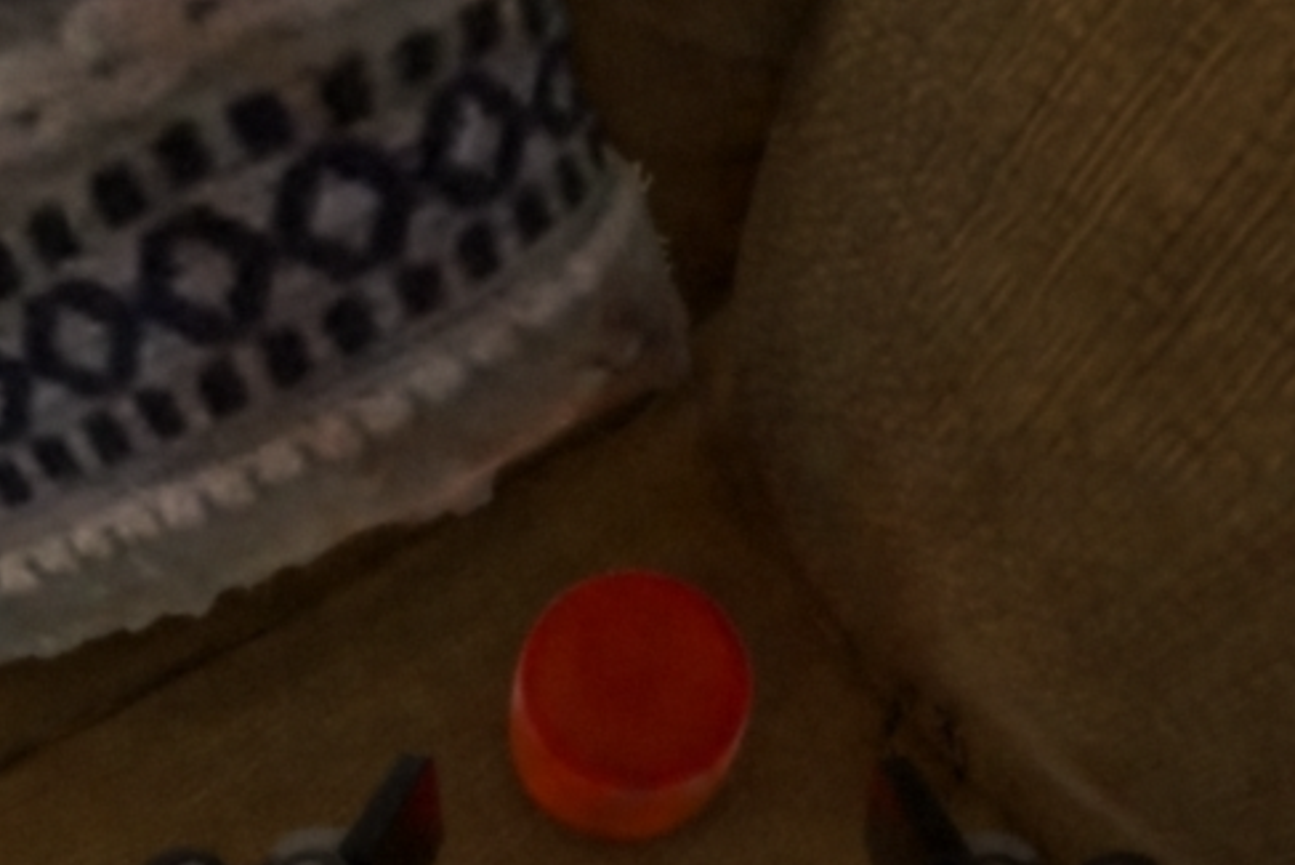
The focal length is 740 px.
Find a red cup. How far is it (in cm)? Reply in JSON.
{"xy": [658, 725], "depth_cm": 17.3}
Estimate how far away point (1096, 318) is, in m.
0.14
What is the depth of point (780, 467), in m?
0.24
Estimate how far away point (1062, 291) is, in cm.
14.6
